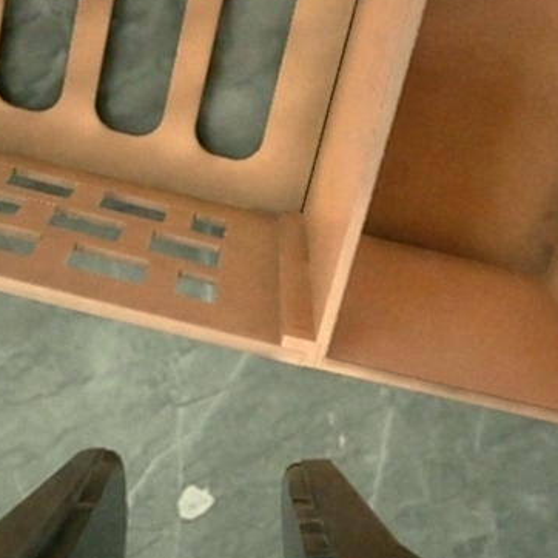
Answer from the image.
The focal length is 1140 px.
In this image, the depth of pixel (537, 356) is roughly 223 millimeters.
The depth of pixel (304, 416) is 297 millimeters.
Of pixel (498, 475) and pixel (472, 372), the camera is closer to pixel (472, 372).
The camera depth at pixel (11, 458) is 301 millimeters.
The offset in depth of pixel (190, 26) relative to pixel (329, 227) is 46 millimeters.
The distance between the lens and the orange file organizer rack at pixel (449, 185) is 273 millimeters.
